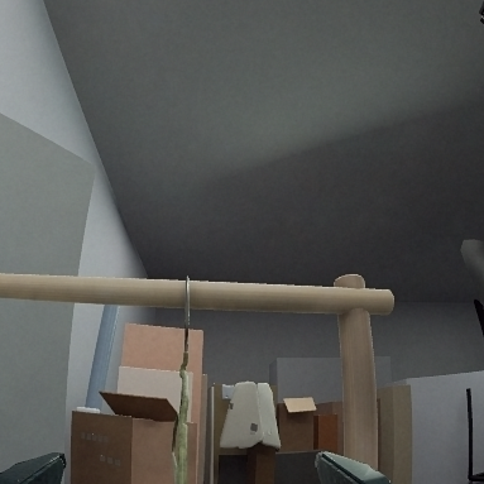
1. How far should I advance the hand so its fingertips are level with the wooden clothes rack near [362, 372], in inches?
6.4
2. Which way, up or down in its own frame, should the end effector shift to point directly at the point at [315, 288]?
up
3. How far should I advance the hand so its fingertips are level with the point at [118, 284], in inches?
7.9
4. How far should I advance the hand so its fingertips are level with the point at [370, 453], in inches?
4.9
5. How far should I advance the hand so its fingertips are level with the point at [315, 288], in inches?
7.9
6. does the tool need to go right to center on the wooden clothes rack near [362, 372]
Yep.
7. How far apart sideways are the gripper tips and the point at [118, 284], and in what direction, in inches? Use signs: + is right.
-2.5
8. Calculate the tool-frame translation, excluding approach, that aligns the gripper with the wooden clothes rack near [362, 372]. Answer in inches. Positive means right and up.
(5.7, -1.6)
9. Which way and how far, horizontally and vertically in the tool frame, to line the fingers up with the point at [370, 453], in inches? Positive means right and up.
(5.9, -4.0)
